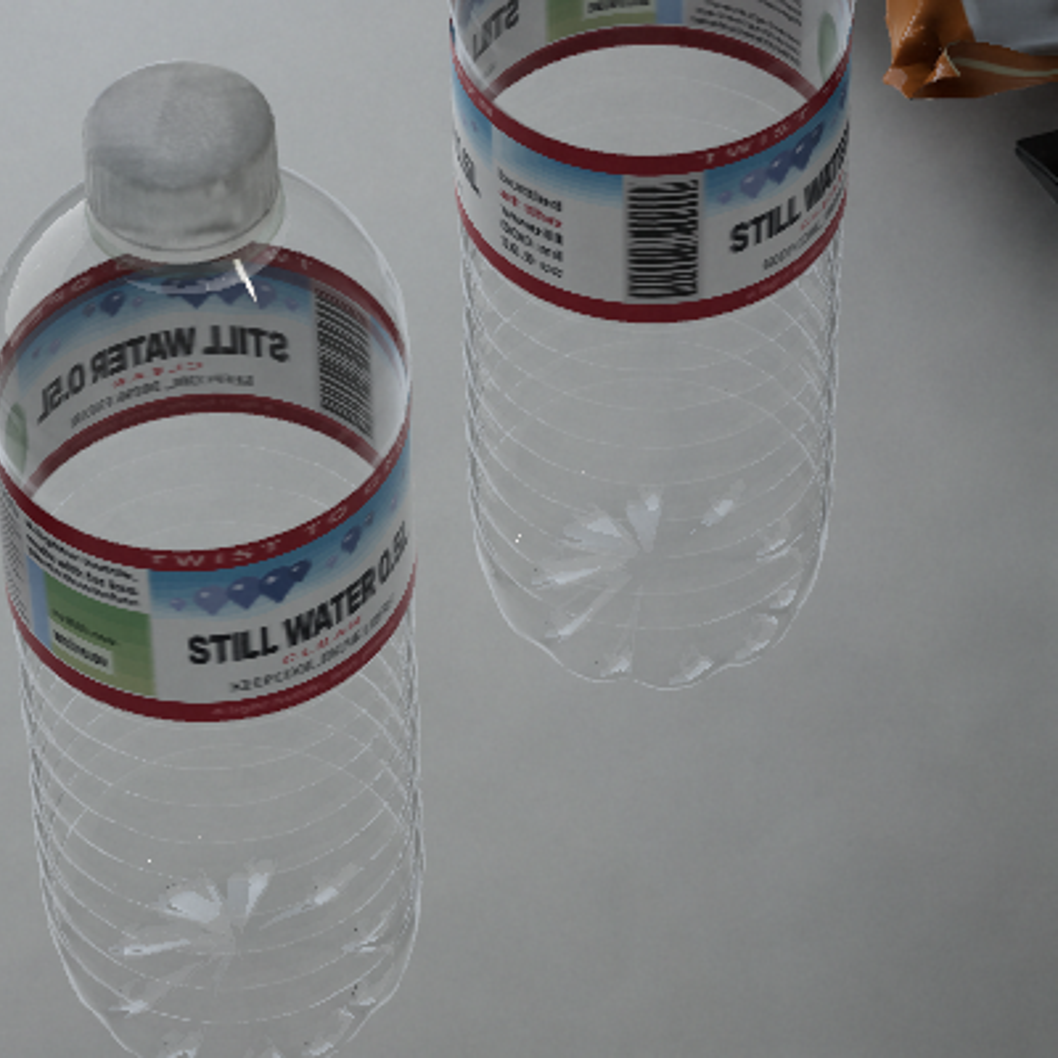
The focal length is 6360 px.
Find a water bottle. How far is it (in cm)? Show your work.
Pixel: (577, 244)
Endpoints: (463, 345), (838, 345)
Apparent size = 838 - 463 = 375 px
True size ≈ 6.2 cm
Depth = focal length × true size / apparent size = 6360 × 6.2 / 375 = 105.2 cm
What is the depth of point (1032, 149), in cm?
116.3
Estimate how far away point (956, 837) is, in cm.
107.8
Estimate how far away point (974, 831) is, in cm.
107.8
